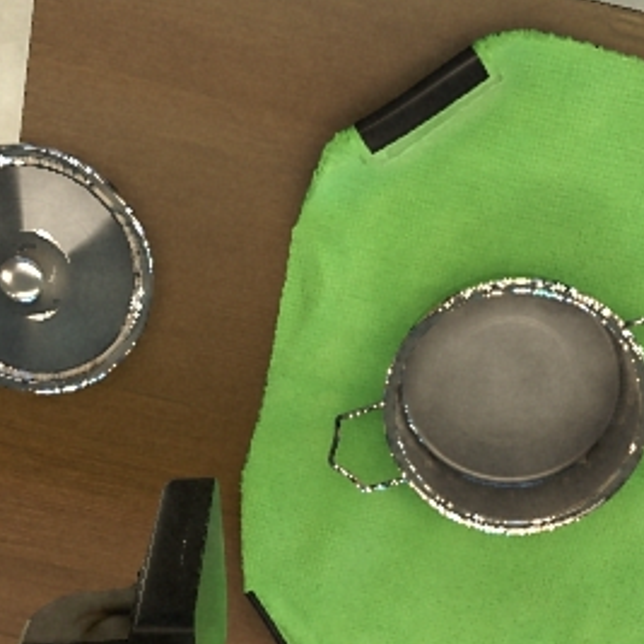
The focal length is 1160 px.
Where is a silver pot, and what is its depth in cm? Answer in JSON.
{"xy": [466, 391], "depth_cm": 45.3}
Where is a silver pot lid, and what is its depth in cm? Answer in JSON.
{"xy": [51, 266], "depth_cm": 44.5}
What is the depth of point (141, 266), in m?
0.443
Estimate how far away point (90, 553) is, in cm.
49.5
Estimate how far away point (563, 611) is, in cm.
48.7
